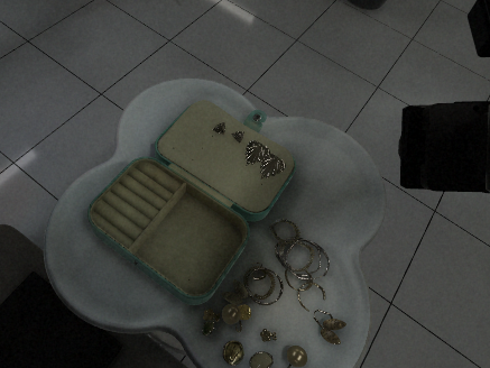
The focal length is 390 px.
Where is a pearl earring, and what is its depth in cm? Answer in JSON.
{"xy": [296, 359], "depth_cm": 37.0}
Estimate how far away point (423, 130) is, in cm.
31.3
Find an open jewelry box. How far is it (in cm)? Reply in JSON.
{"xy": [149, 194], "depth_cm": 43.8}
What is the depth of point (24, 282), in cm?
65.6
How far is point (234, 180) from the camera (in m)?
0.461
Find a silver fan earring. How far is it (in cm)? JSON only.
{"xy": [257, 155], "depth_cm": 47.5}
